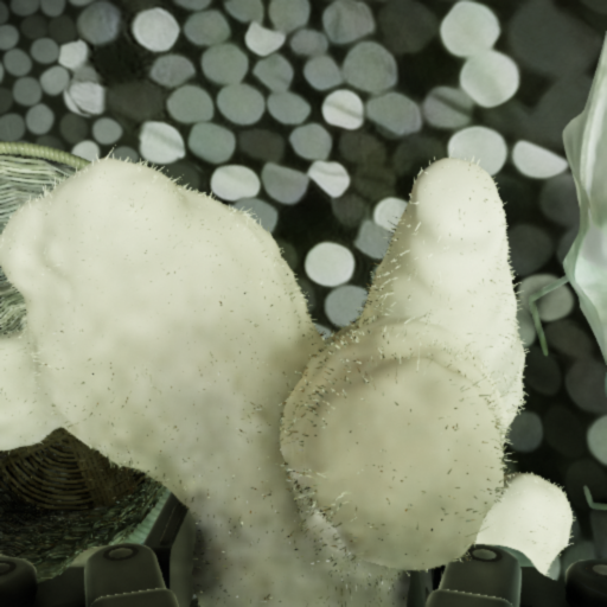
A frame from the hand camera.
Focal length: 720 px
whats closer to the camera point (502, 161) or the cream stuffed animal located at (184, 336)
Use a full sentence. Of point (502, 161) and the cream stuffed animal located at (184, 336), nearest the camera position is the cream stuffed animal located at (184, 336).
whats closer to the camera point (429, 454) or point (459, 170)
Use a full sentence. Of point (429, 454) and point (459, 170), nearest the camera position is point (429, 454).
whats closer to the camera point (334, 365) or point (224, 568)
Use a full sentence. Of point (334, 365) and point (224, 568), nearest the camera position is point (334, 365).
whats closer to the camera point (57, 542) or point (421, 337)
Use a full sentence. Of point (57, 542) and point (421, 337), nearest the camera position is point (421, 337).
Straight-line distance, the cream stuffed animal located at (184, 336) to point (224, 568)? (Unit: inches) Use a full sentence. The real-world distance between the cream stuffed animal located at (184, 336) and point (224, 568) is approximately 2 inches.
